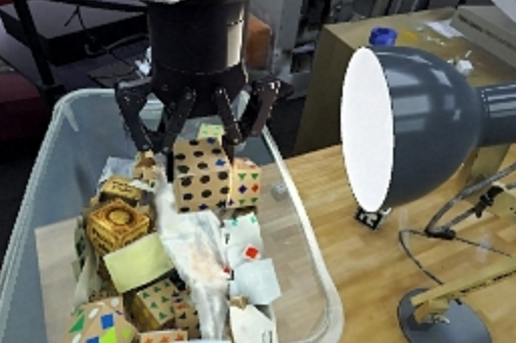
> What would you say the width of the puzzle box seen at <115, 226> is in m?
0.075 m.
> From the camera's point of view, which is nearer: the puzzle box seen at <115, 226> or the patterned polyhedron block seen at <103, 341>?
The patterned polyhedron block.
